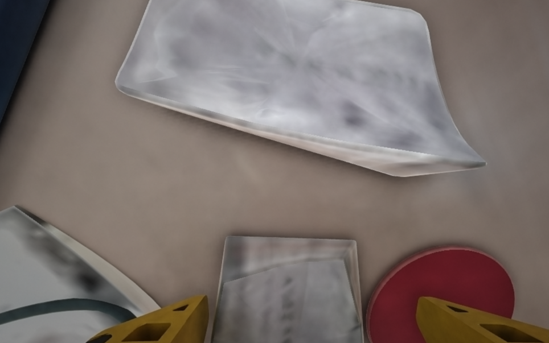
distance from camera to the spot at pixel (478,337):
61 mm
distance from camera to the spot at pixel (153,109):
89 mm
distance from camera to the spot at pixel (335,57):
68 mm
distance from camera to the spot at pixel (274,240):
100 mm
distance from camera to the spot at pixel (305,173):
98 mm
distance from camera to the spot at pixel (128,39):
84 mm
the spot at pixel (90,144) depth estimate:
92 mm
